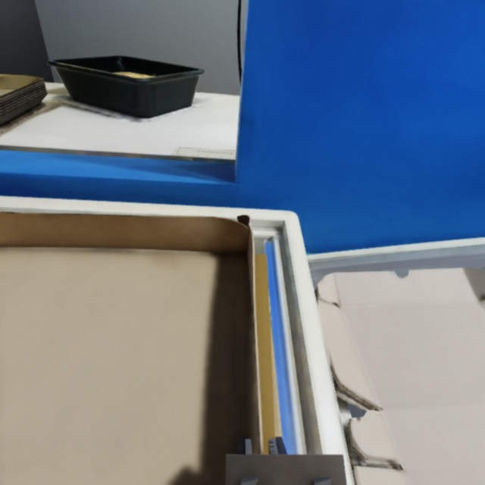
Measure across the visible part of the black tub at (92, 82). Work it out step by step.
Actual size: about 39.9 cm
Opposite edges: (57, 73), (193, 97)
Apparent size = sqrt((193 - 57)^2 + (97 - 73)^2) = 138 px
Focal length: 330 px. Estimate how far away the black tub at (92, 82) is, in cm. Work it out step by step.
Depth = focal length * actual size / apparent size = 330 * 39.9 / 138 = 95.4 cm
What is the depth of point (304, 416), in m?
0.362
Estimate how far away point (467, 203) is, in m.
0.607
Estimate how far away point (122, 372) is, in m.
0.245
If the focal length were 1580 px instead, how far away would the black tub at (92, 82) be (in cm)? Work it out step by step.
Depth = focal length * actual size / apparent size = 1580 * 39.9 / 138 = 456.8 cm
